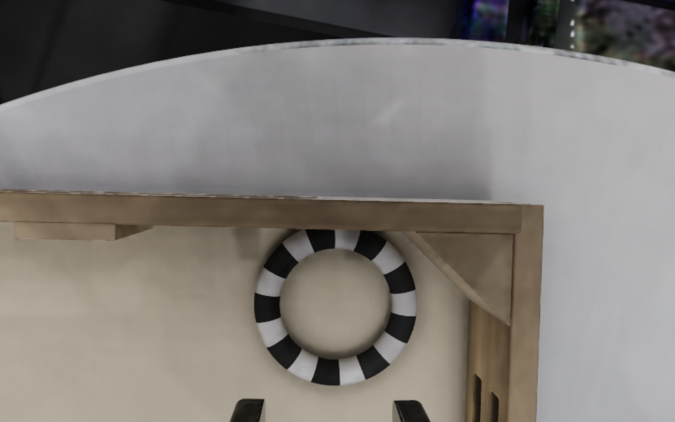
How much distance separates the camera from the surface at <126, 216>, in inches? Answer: 7.7in
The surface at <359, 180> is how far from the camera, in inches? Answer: 9.9in
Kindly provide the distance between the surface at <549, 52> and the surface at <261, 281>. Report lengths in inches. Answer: 5.5in
